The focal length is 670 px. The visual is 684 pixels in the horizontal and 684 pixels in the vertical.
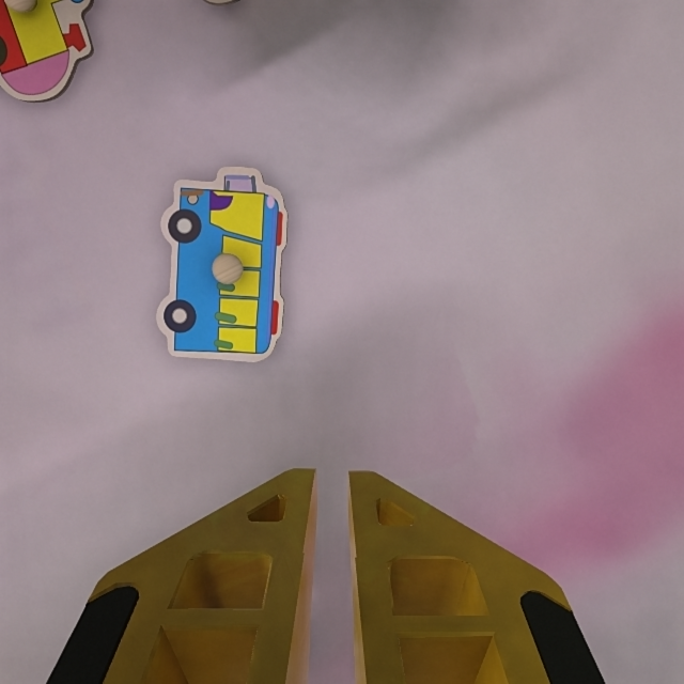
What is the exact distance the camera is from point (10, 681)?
12.45 inches

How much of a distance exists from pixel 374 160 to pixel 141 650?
0.24 m

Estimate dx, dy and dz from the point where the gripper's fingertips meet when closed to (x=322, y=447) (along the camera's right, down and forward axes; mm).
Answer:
(-7, 23, 188)

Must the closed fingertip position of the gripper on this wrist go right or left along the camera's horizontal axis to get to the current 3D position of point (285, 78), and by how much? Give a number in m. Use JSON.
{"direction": "left", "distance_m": 0.021}

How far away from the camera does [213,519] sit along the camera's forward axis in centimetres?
9.5

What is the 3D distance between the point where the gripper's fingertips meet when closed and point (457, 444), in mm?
196

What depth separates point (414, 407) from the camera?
29.8cm

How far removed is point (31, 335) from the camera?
0.29 m

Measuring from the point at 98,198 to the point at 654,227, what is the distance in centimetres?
23.8

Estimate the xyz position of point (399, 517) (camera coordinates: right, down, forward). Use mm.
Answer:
(8, 26, 99)

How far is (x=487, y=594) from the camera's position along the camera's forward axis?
8.2 centimetres

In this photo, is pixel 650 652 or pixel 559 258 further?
pixel 650 652

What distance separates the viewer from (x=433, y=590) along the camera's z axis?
0.313 ft

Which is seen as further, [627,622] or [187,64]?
[627,622]

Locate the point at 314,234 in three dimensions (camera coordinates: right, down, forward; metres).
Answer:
(-0.012, -0.046, 0.289)

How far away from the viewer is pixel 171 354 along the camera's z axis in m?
0.29

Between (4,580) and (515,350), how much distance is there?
0.26 meters

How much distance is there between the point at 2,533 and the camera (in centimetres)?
30.7

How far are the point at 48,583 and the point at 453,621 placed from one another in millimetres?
286

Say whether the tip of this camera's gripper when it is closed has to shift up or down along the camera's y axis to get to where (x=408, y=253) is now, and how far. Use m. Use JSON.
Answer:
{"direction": "up", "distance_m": 0.062}

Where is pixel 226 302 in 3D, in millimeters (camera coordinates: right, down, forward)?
(-50, -17, 289)

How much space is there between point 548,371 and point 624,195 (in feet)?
0.27

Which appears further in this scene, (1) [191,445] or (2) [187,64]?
(1) [191,445]

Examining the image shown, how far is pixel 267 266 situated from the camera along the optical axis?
0.29 m

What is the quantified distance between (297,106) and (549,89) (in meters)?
0.10
